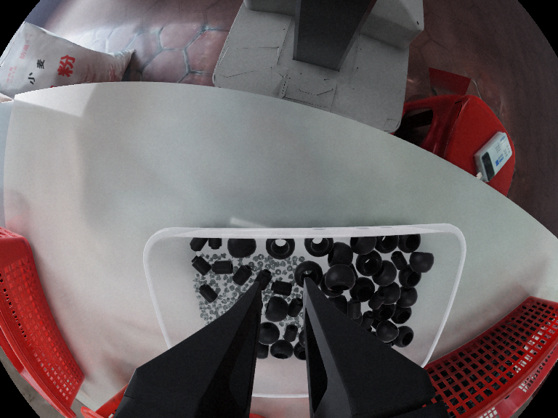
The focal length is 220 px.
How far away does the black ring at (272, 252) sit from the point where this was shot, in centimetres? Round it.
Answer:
13 cm
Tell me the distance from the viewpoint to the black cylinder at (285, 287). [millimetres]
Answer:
130 mm
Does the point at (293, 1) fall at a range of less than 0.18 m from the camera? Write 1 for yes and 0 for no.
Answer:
0
